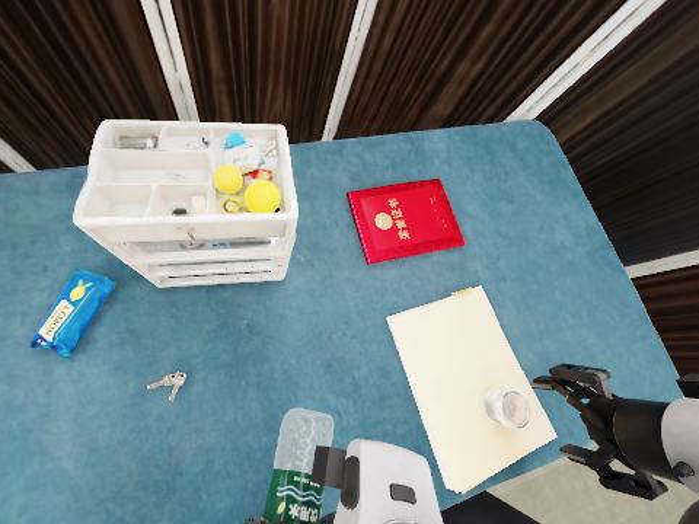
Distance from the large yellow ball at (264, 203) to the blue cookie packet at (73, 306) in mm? 351
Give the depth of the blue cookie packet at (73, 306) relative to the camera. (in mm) 404
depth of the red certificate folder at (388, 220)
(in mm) 620
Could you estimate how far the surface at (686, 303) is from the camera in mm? 999
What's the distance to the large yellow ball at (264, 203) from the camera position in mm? 333
